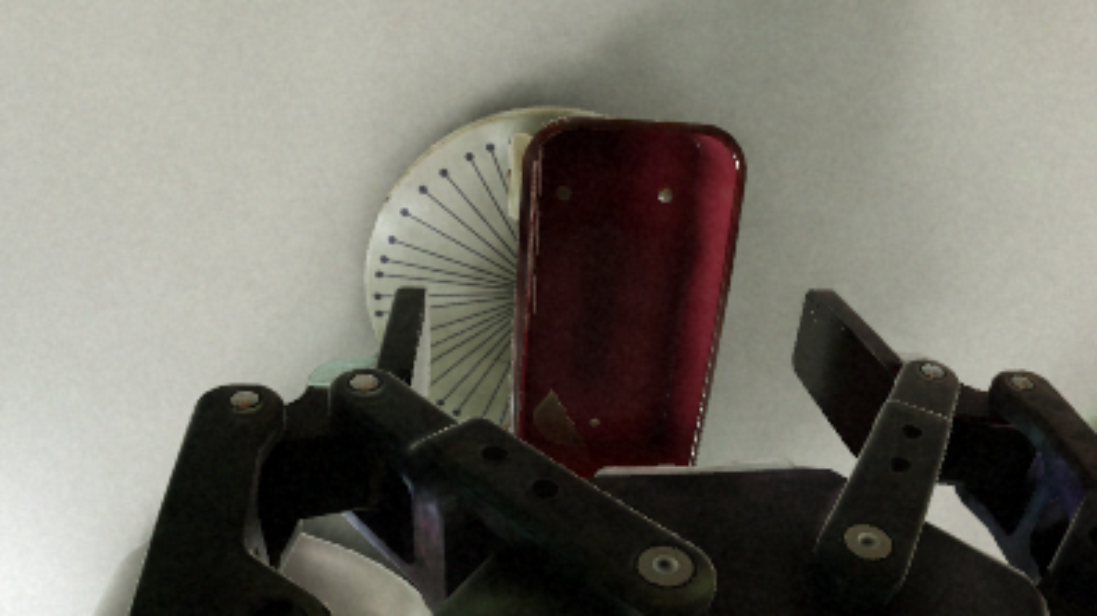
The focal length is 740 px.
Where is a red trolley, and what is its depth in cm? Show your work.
Position in the image: (587, 270)
Opposite edges: (513, 296), (726, 301)
Span in pixels = √((726 − 513)² + (301 − 296)²) = 213 px
Actual span ≈ 4.9 cm
Distance = focal length × actual span ÷ span in pixels = 740 × 4.9 ÷ 213 = 17.0 cm
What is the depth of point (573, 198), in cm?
17.2
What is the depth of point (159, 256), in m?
0.21
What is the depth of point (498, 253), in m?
0.20
